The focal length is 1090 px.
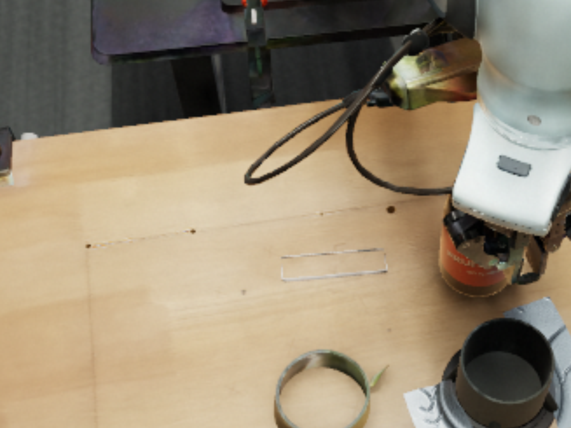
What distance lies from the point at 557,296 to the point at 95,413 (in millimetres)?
436

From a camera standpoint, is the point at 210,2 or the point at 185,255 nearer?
the point at 185,255

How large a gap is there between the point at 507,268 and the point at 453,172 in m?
0.26

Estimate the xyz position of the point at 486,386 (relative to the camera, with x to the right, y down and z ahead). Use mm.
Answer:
(179, 154, 967)

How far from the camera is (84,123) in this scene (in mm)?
2290

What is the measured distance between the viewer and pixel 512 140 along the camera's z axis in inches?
26.31

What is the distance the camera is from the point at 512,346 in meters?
0.97

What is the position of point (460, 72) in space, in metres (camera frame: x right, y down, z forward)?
(0.120, -0.098, 0.746)

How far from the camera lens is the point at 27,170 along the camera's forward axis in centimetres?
114.4

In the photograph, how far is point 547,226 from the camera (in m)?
0.66

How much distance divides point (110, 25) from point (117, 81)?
1085 mm

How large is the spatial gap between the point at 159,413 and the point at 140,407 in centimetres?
1.8

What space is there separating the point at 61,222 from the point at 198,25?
30.2cm

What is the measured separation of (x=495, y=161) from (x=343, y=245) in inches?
16.04

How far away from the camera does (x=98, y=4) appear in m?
1.29

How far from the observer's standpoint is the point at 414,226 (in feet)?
3.51

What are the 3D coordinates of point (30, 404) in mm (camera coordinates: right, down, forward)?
(-225, 169, 999)

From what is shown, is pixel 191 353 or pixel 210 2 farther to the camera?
pixel 210 2

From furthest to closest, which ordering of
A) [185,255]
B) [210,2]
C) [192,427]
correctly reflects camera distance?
[210,2], [185,255], [192,427]

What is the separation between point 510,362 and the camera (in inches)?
38.48

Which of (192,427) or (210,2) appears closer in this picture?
(192,427)

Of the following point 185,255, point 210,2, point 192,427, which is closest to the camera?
point 192,427

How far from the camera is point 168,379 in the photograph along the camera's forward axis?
100.1 cm
